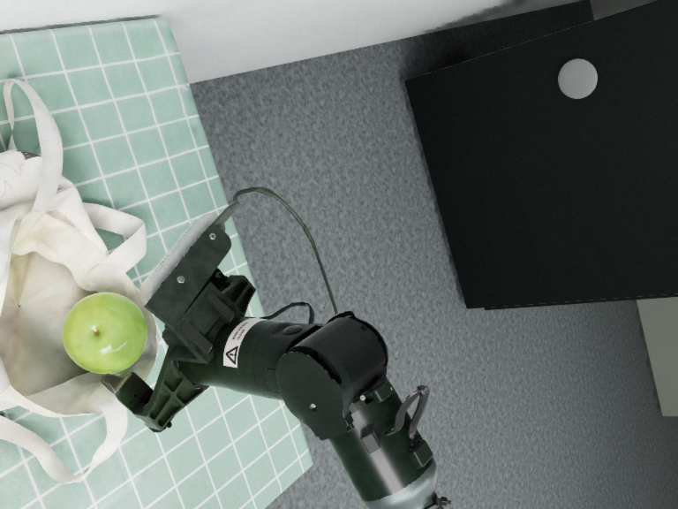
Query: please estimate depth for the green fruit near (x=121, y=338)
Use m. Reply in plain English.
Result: I'd say 0.671 m.
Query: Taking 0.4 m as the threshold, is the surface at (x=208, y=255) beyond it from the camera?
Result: yes
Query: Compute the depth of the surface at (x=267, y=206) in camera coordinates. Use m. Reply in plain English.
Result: 2.046 m from the camera.
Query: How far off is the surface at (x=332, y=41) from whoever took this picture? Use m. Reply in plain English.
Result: The depth is 1.956 m.
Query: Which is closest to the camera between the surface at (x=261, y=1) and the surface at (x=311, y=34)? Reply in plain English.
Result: The surface at (x=261, y=1), I think.
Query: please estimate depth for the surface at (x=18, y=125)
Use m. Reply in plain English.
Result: Somewhere near 0.714 m.
